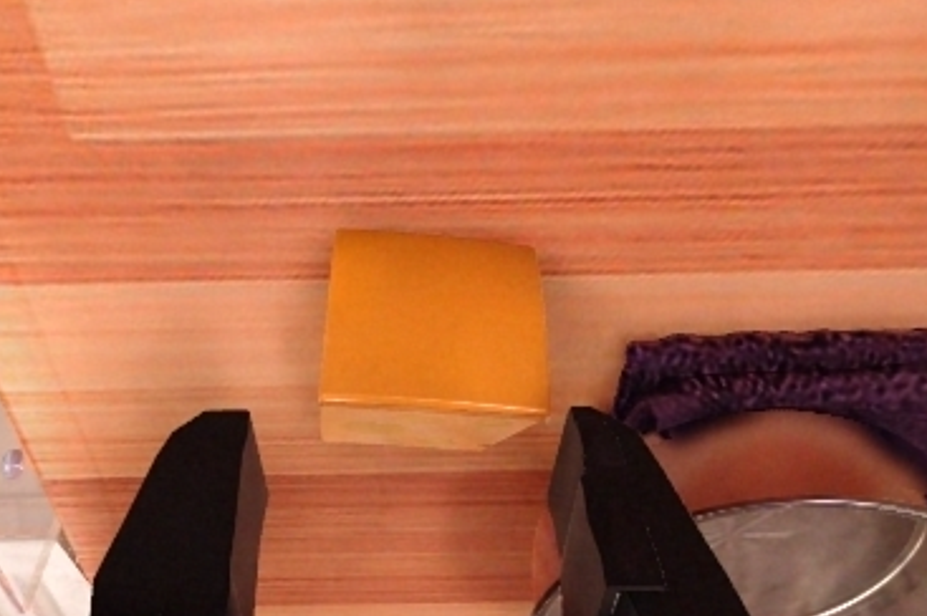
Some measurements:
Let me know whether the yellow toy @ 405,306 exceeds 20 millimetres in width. Yes.
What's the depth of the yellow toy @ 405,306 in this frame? 130 millimetres.
